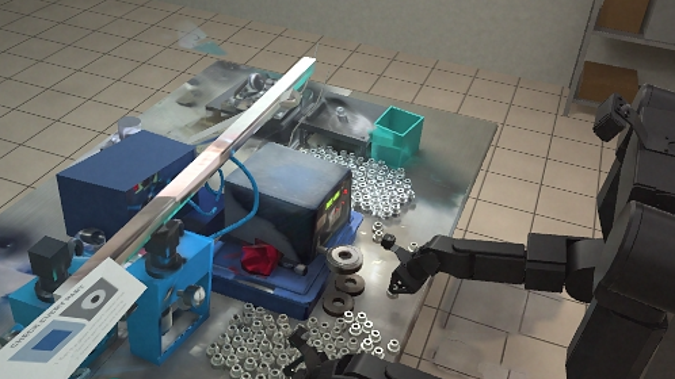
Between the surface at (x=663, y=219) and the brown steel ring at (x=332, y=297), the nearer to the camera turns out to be the surface at (x=663, y=219).
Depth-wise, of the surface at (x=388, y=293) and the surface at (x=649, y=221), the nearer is the surface at (x=649, y=221).
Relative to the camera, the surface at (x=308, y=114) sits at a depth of 220 centimeters.
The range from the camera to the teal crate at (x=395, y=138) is 216 centimeters.
